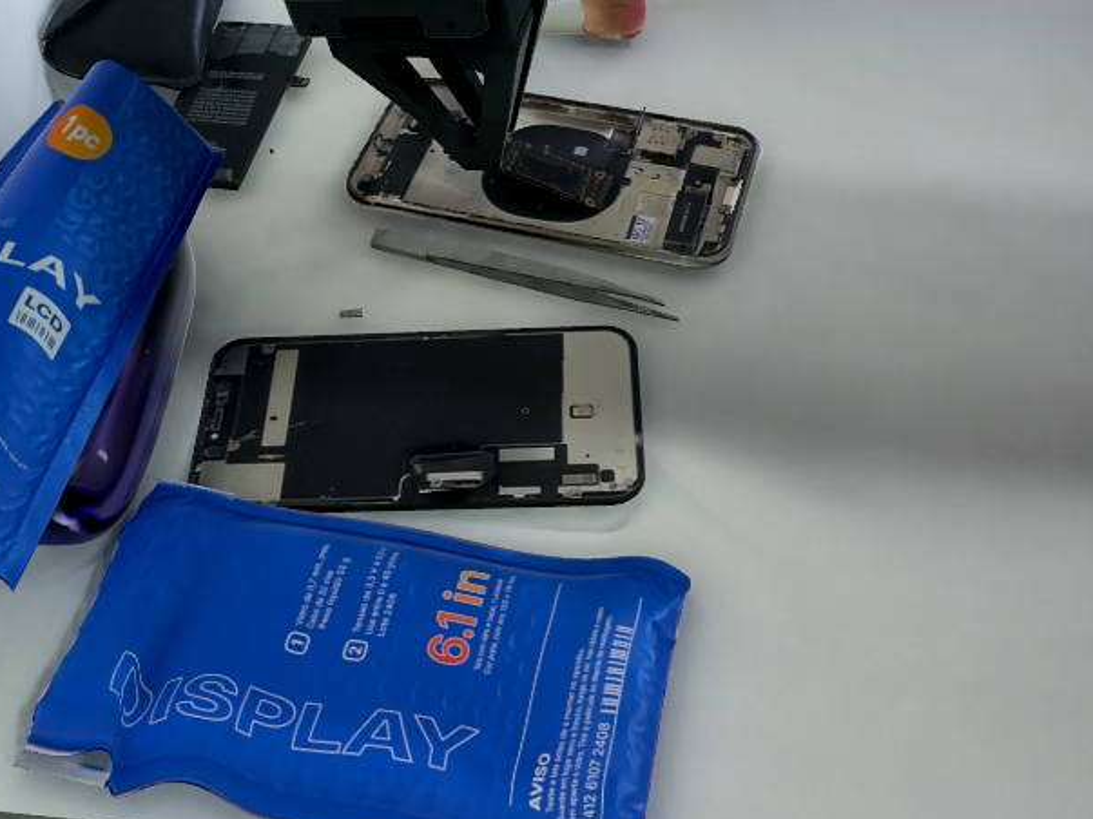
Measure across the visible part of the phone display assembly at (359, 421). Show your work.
Real size ~ 14.9 cm
Edge pixels: (197, 426), (641, 414)
Size in the image = sqrt((641 - 197)**2 + (426 - 414)**2) = 444 px
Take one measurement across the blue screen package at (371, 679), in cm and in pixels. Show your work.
Real size ~ 16.7 cm
Edge pixels: (80, 629), (659, 729)
Size in the image = sqrt((659 - 80)**2 + (729 - 629)**2) = 588 px
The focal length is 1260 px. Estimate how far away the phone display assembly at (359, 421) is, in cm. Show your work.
Depth = focal length * real size / size in the image = 1260 * 14.9 / 444 = 42.3 cm
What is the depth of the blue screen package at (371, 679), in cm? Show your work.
Depth = focal length * real size / size in the image = 1260 * 16.7 / 588 = 35.8 cm
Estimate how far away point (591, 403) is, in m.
0.418
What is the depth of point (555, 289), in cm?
45.3
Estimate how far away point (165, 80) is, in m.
0.522
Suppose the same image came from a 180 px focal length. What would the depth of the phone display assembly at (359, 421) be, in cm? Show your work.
Depth = focal length * real size / size in the image = 180 * 14.9 / 444 = 6.0 cm
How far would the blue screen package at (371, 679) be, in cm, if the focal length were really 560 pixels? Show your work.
Depth = focal length * real size / size in the image = 560 * 16.7 / 588 = 15.9 cm
